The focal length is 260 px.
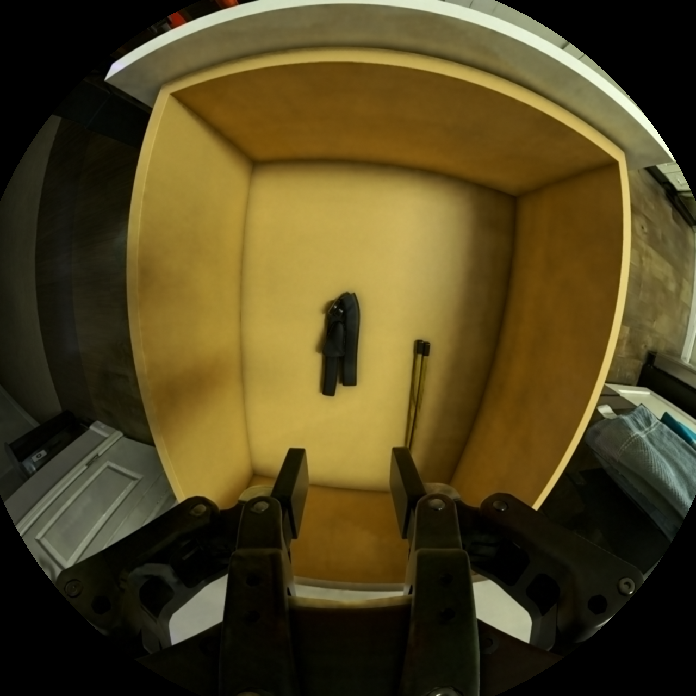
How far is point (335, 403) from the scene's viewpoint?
0.357 meters

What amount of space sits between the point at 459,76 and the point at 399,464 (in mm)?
219

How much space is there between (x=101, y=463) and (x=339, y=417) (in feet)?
4.480

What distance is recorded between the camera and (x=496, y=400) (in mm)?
306

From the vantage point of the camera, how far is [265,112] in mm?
148

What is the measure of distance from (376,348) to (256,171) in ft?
0.928

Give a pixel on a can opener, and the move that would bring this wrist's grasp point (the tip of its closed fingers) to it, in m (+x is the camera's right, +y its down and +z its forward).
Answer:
(341,343), offset (-0.009, -0.058, 0.198)

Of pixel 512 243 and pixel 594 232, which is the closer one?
pixel 594 232

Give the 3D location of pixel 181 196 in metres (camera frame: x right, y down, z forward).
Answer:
(-0.138, -0.126, 0.159)

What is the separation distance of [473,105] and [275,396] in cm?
39.6

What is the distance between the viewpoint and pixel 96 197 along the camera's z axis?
2.190ft

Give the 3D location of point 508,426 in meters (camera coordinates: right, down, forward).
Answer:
(0.196, 0.095, 0.267)

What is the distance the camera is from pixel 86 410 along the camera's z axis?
104.0cm

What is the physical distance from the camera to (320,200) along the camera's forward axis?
279mm

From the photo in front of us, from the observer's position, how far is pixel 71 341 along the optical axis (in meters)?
0.900

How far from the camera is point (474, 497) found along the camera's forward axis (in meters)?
0.302

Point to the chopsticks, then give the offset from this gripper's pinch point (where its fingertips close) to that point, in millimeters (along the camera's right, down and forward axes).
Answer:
[424, 354], offset (97, -45, 210)

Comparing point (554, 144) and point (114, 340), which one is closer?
point (554, 144)

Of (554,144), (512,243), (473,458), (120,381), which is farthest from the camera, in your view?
(120,381)
